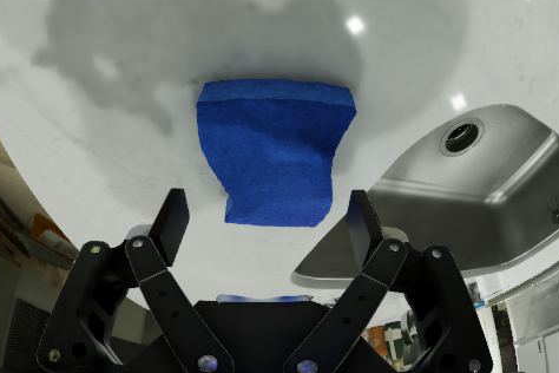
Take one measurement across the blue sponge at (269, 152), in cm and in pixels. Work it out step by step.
True size ≈ 6.9 cm
Opposite edges: (201, 150), (334, 154)
Apparent size = √((334 - 201)² + (154 - 150)²) = 133 px
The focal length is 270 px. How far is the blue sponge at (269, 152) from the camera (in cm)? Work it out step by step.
Depth = focal length × true size / apparent size = 270 × 6.9 / 133 = 14.0 cm
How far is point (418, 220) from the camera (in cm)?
56.7
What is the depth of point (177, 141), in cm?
16.7
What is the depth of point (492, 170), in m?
0.573
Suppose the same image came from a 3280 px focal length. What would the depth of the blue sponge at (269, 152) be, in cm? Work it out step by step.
Depth = focal length × true size / apparent size = 3280 × 6.9 / 133 = 170.2 cm
